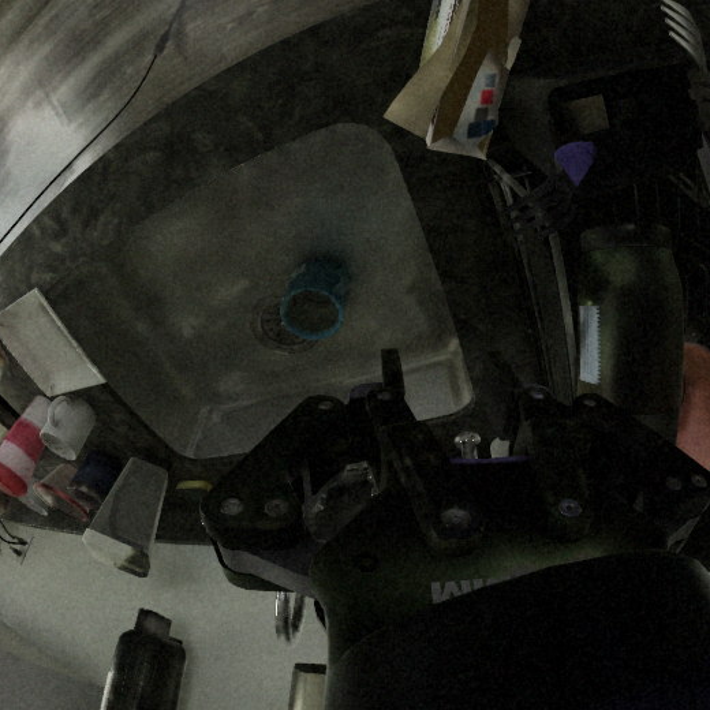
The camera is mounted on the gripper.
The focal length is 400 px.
Looking through the camera, the off-white rectangular slab located at column 37, row 351 is about 499 mm away.
The spot at column 105, row 597 and the off-white rectangular slab located at column 37, row 351 sit about 574 mm from each other.
The distance between the lens and the spot at column 400, row 74 is 262 mm.
As far as I can tell, the spot at column 105, row 597 is 655 mm from the camera.
As the crow flies, the spot at column 388, row 393 to the spot at column 400, row 74 is 274 mm.
Looking at the spot at column 100, row 408 and the spot at column 89, row 15, the one further back is the spot at column 89, row 15.
The z-distance from the camera to the spot at column 388, row 393 is 126 mm.
The range from the camera to the spot at column 370, row 668 is 40 mm.
